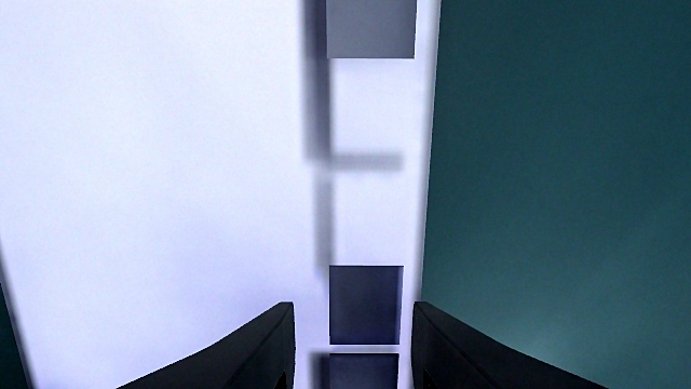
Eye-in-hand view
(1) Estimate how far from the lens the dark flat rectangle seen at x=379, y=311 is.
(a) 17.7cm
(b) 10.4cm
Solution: b
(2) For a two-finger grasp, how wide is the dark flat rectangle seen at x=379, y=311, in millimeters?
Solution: 16mm
